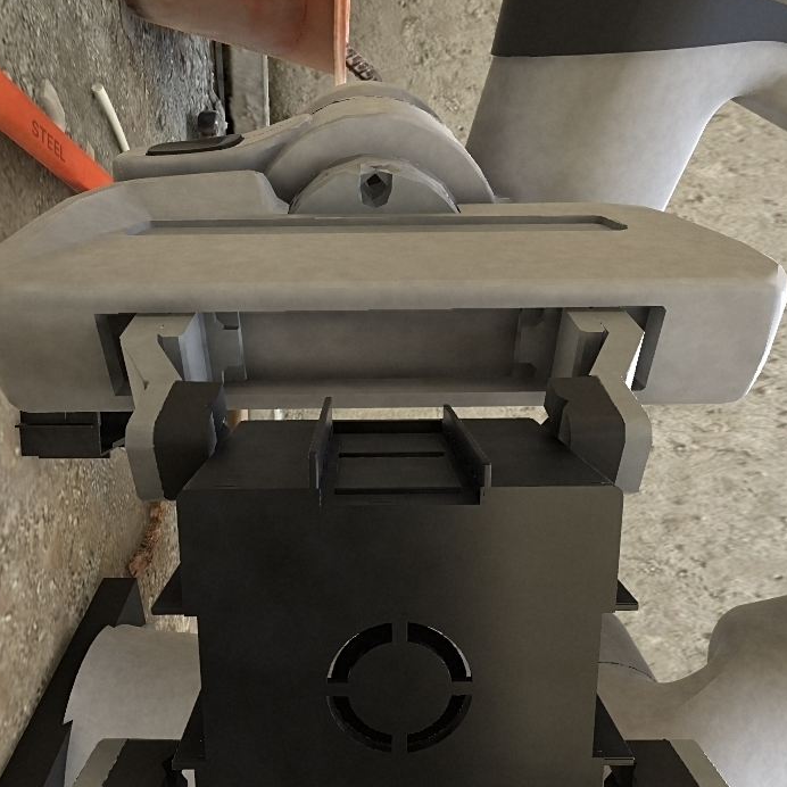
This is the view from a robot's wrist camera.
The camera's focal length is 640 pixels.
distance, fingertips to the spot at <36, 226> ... 15.7 cm
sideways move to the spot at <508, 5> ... right by 5.3 cm
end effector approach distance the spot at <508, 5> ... 17.8 cm
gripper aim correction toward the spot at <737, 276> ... right by 8.1 cm; up by 9.0 cm
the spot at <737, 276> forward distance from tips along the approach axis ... 4.6 cm
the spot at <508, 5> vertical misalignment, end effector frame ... up by 19.9 cm
